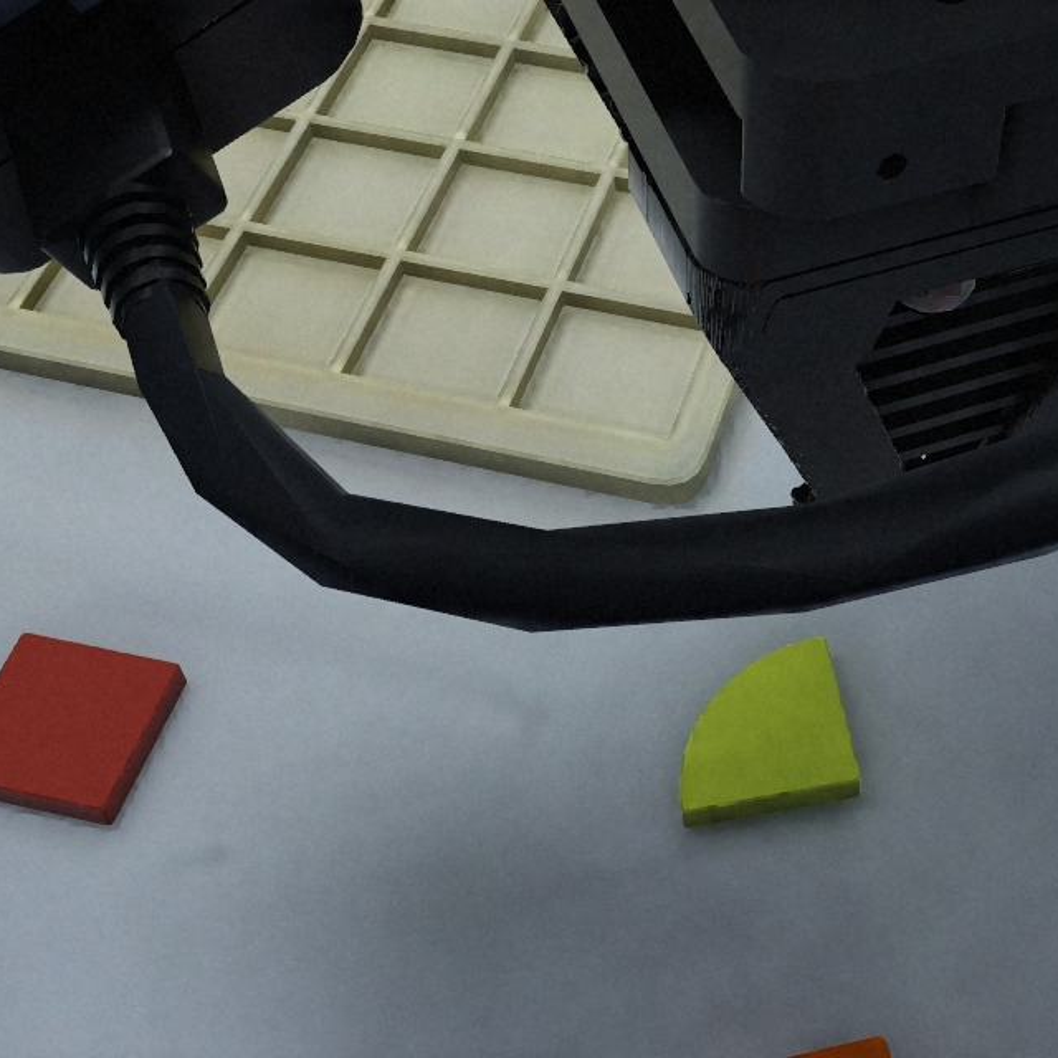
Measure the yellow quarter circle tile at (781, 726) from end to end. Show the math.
Actual span ≈ 2.3 cm
Edge pixels: (686, 744), (844, 715)
Apparent span = sqrt((844 - 686)^2 + (744 - 715)^2) = 161 px
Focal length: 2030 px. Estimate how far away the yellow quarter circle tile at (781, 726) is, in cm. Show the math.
Distance = focal length * actual span / apparent span = 2030 * 2.3 / 161 = 29.0 cm
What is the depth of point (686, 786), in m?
0.29
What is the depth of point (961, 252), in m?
0.17
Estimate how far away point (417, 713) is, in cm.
30.1
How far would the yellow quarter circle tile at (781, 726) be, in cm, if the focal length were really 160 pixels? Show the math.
Distance = focal length * actual span / apparent span = 160 * 2.3 / 161 = 2.3 cm
